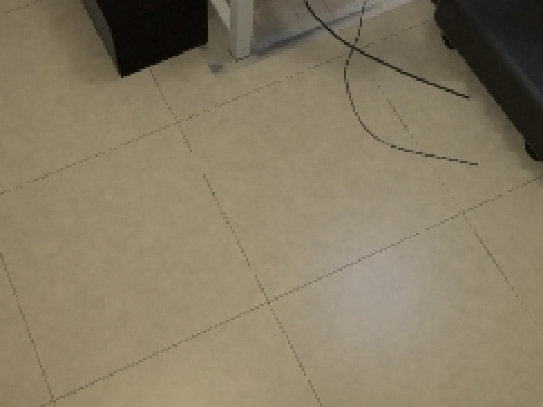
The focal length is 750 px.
Query: How much distance separates the camera from the spot at (389, 396)? [m] A rough figure will do. Reply in plain English.
Result: The camera is separated from the spot at (389, 396) by 1.9 metres.
Query: Which is the closer of the two, the spot at (155, 68) or the spot at (5, 298)? Reply in plain English.
Result: Weighing the spot at (155, 68) against the spot at (5, 298) for camera distance, the nearer is the spot at (5, 298).
Query: Distance of the spot at (79, 240) from the lens? [m] A rough figure will do. Reply in plain English.
Result: By my estimate, the spot at (79, 240) is 2.1 metres from the camera.
Query: Estimate the true distance between the spot at (79, 240) and the spot at (414, 329). [m] A rough figure will do. Reply in plain English.
Result: The direct distance between the spot at (79, 240) and the spot at (414, 329) works out to 0.9 metres.
Query: distance between the spot at (479, 206) and the spot at (155, 68)? [m] A rough figure will do. Reply in plain English.
Result: A string stretched from the spot at (479, 206) to the spot at (155, 68) would measure 1.0 metres.
Query: Checking: how far is the spot at (479, 206) from my camera right now? [m] A rough figure will do. Reply in plain English.
Result: In camera coordinates, the spot at (479, 206) has a depth of 2.2 metres.
Query: What depth does the camera see the spot at (443, 157) at? [m] A rough figure will do. Reply in plain English.
Result: The range from the camera to the spot at (443, 157) is 2.2 metres.
